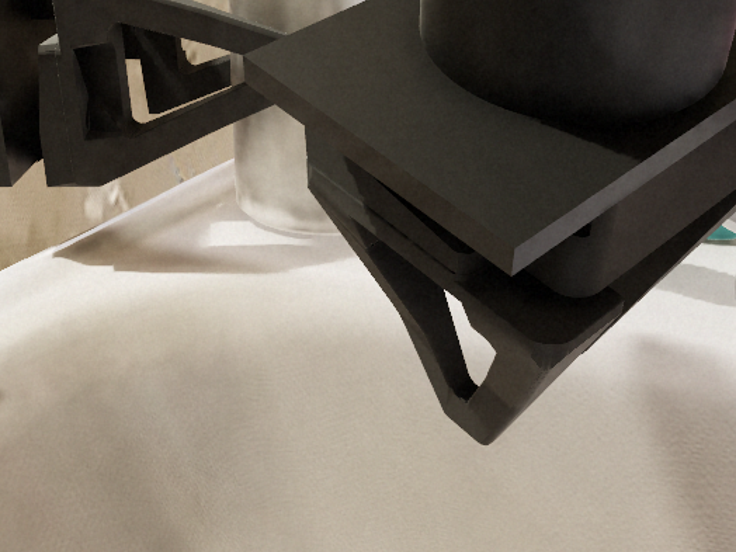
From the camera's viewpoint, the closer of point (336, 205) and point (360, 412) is point (336, 205).
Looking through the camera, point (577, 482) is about 13.1 inches away.
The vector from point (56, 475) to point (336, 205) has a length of 6.2 inches.
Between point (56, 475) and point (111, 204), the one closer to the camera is point (56, 475).
